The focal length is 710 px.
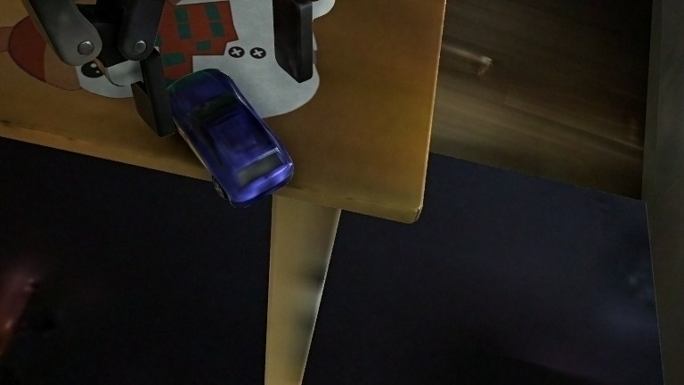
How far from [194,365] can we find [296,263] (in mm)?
422

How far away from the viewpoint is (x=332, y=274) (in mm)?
890

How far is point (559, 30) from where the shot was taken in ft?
6.339

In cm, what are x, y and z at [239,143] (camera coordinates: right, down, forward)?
(-4.2, -2.0, 29.1)

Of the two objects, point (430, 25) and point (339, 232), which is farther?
point (339, 232)

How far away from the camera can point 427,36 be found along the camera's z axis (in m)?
0.377

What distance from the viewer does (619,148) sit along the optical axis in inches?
66.86

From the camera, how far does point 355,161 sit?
320 millimetres

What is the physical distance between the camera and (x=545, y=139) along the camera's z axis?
5.512 ft

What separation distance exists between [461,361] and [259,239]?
290 mm

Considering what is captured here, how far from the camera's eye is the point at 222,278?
865mm

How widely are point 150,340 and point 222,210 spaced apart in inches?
7.67

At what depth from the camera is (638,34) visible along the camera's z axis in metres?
1.973

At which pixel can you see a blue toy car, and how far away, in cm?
(263, 167), 29.2 cm

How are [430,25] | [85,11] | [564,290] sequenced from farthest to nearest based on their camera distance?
1. [564,290]
2. [430,25]
3. [85,11]

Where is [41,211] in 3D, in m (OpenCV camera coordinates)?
(-0.373, 0.024, 0.885)

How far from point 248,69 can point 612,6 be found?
6.340 ft

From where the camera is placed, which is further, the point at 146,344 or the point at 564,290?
the point at 564,290
